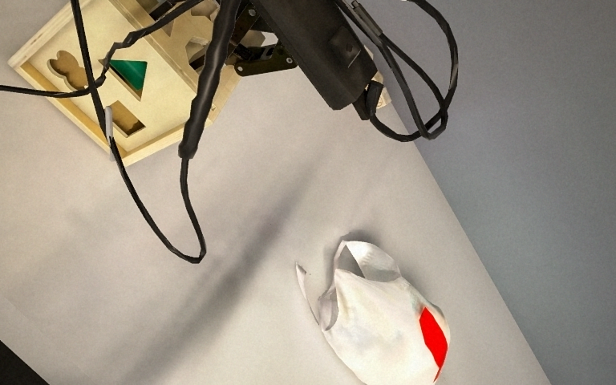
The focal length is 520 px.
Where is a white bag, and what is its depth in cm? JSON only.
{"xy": [392, 311], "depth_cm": 70.6}
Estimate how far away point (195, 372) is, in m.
0.536
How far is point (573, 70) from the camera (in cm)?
88.0
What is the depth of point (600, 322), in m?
1.179
